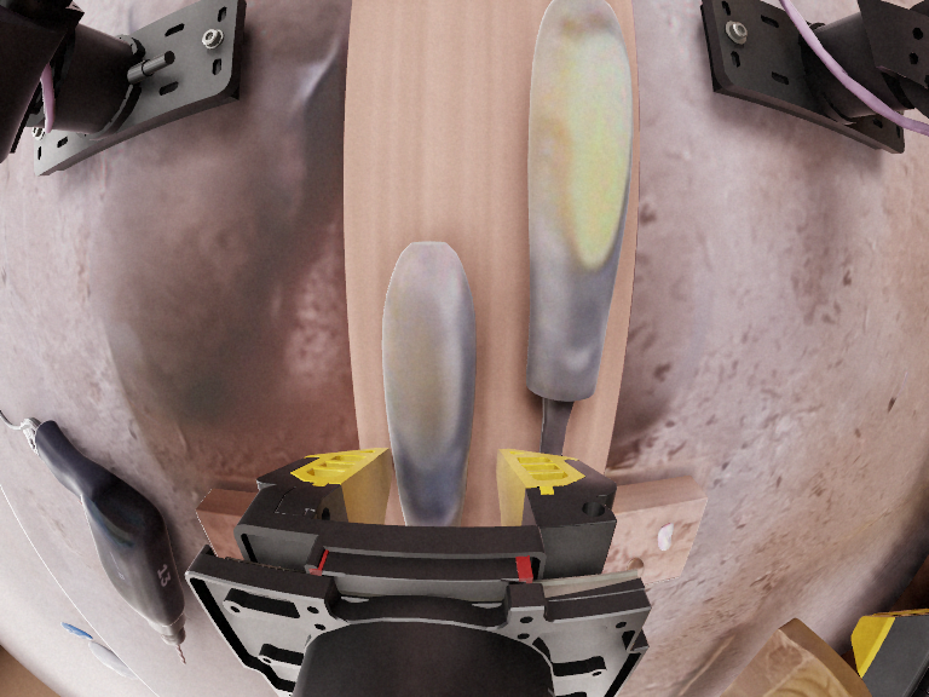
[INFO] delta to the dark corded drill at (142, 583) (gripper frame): left 27.0 cm, then down 16.8 cm, then forward 1.4 cm
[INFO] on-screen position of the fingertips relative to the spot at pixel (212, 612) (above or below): above
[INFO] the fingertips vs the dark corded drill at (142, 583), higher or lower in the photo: higher
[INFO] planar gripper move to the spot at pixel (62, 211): left 30.5 cm, then up 14.0 cm
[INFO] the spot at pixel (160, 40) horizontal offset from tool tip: left 17.0 cm
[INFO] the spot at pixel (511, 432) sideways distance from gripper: right 2.9 cm
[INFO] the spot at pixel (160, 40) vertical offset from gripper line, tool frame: up 22.5 cm
